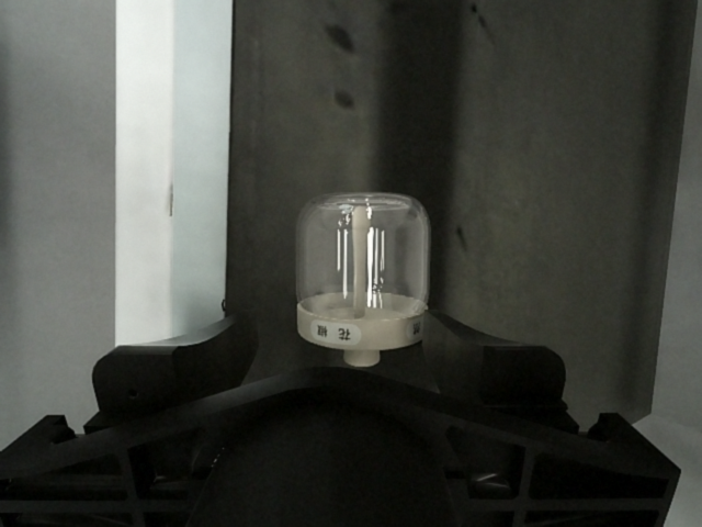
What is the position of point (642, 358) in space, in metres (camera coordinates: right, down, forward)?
(0.483, 0.157, 0.536)

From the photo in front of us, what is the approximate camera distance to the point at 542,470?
80mm

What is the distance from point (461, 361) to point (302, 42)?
0.213 metres

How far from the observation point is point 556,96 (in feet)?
1.160

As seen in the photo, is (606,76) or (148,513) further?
(606,76)

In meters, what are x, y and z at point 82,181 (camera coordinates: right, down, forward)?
(-0.680, -0.207, 0.819)

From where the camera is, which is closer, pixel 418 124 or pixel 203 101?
pixel 203 101

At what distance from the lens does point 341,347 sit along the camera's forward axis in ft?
0.537

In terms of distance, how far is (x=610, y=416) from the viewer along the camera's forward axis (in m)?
0.091

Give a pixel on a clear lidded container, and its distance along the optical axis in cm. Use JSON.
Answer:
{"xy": [365, 245], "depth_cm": 15.6}

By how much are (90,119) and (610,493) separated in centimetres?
111.4

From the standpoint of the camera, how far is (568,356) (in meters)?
0.414

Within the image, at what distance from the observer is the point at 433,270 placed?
284 mm

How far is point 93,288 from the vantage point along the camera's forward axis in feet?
2.781

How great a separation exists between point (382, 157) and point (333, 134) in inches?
1.68

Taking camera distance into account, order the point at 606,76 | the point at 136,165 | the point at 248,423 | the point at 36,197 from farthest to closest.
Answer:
the point at 36,197 → the point at 606,76 → the point at 136,165 → the point at 248,423

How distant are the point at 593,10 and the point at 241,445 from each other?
0.548 meters

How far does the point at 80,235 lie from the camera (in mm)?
825
